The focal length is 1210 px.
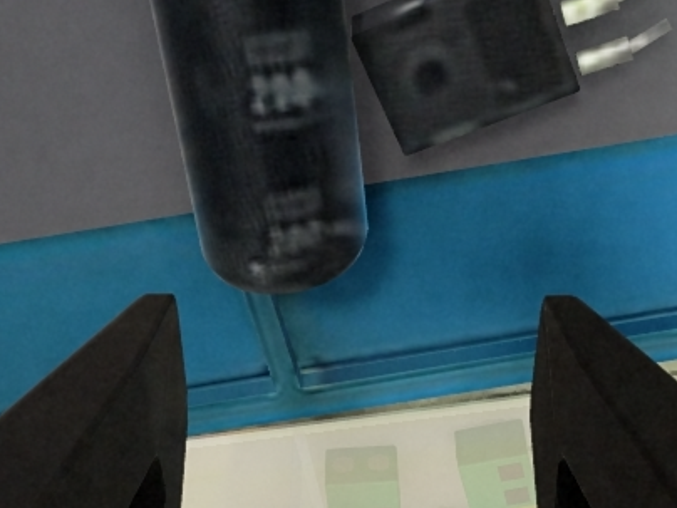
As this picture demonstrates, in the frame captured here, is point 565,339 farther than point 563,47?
No

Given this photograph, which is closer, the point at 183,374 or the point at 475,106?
the point at 183,374

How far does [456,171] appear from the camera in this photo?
149mm

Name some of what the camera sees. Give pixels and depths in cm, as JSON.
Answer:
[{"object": "large black capacitor", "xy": [237, 84], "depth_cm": 11.7}]

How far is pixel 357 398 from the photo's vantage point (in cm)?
16.7

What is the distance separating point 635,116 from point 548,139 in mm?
10

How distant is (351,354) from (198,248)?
0.087ft

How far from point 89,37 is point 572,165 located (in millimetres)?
59

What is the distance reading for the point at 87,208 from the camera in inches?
5.87

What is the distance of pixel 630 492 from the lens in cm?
7.4

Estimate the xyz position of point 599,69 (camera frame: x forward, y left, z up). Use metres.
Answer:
(0.133, -0.029, 0.020)

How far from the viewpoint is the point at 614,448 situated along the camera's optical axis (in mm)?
78

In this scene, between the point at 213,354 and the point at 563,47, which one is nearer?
the point at 563,47

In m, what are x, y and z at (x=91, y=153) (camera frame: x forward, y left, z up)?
(0.145, 0.029, 0.012)

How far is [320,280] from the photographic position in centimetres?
13.2

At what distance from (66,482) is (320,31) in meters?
0.061

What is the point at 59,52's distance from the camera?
0.451ft

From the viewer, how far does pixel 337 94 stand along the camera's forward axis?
123mm
